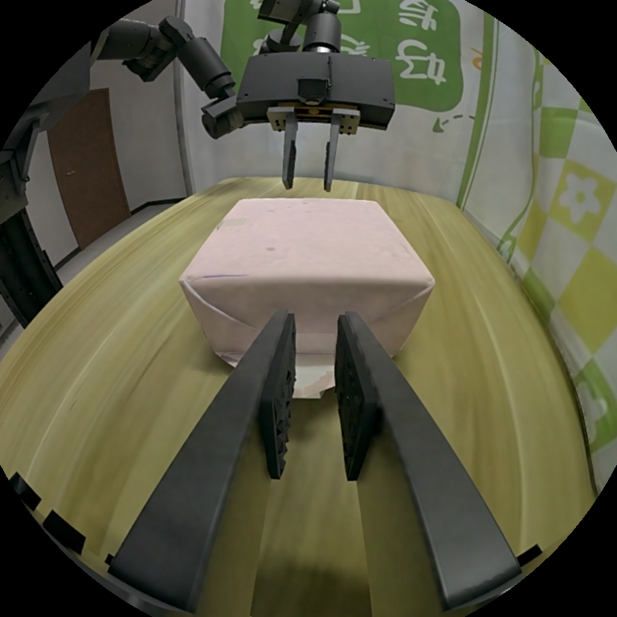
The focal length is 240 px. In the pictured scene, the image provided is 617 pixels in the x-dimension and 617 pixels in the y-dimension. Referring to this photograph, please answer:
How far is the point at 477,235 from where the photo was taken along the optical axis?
1.048 feet

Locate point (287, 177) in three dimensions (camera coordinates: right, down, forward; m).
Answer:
(-0.019, -0.115, 0.187)

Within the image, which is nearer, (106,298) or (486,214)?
(106,298)

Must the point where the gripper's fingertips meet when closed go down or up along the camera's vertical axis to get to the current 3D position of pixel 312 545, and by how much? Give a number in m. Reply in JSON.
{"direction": "down", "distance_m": 0.090}

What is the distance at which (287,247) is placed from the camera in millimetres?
119

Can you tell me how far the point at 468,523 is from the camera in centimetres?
1.2

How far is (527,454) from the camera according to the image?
8.3cm

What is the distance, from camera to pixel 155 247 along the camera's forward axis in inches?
10.42

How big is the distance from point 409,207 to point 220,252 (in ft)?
1.278

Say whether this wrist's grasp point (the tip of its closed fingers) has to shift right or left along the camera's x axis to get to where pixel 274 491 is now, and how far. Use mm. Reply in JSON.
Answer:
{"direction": "left", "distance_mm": 18}

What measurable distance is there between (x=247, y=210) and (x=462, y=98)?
0.610 meters

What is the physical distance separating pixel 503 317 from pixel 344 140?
1.706 ft

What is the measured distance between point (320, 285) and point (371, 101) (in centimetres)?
20.1

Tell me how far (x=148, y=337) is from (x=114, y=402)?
59 mm

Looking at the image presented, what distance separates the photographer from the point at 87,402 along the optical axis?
0.105 m

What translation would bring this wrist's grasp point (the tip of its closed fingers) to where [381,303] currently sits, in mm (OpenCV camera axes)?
(33, -15, 33)

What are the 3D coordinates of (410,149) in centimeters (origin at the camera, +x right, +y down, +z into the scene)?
(23.7, -37.0, 43.5)

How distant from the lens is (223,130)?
354mm

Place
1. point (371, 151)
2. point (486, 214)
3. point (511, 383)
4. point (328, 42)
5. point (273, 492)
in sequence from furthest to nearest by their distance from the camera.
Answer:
point (371, 151)
point (486, 214)
point (328, 42)
point (511, 383)
point (273, 492)

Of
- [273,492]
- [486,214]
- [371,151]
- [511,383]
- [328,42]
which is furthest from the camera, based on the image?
[371,151]

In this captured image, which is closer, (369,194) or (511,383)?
(511,383)

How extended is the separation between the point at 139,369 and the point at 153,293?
0.088 m

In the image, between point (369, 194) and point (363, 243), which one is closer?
point (363, 243)

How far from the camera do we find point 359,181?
1.752ft

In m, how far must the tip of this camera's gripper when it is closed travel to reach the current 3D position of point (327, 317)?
0.041

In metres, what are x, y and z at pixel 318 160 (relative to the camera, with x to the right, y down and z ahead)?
(0.025, -0.366, 0.510)

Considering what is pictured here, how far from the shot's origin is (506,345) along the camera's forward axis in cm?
15.0
